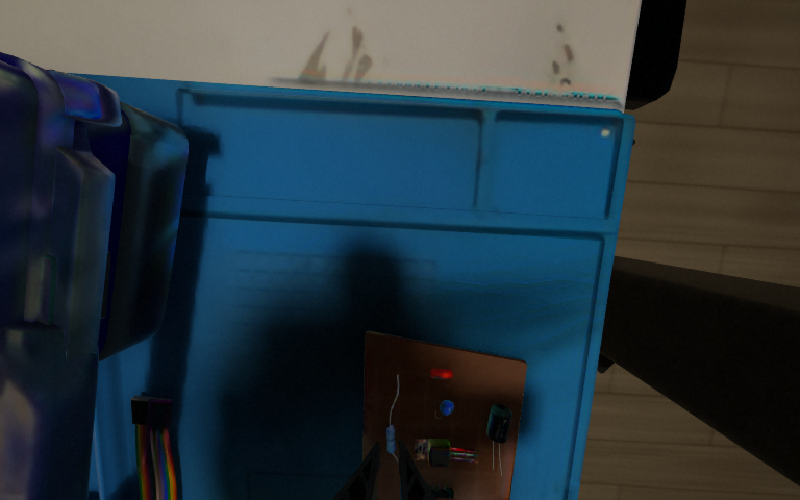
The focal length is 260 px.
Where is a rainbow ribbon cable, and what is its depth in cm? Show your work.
Position in the image: (147, 415)
Edges: (135, 448), (170, 447)
Size in the image = √((170 - 135)² + (448 - 447)²) = 35 px
Physical size ≈ 1.7 cm
Distance from the camera = focal length × physical size / size in the image = 260 × 1.7 / 35 = 12.6 cm
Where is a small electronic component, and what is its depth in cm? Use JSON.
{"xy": [426, 450], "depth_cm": 11.8}
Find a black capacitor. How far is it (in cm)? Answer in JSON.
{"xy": [502, 417], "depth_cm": 11.0}
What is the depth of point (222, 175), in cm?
10.9
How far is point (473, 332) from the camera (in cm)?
11.7
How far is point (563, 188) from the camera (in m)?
0.109
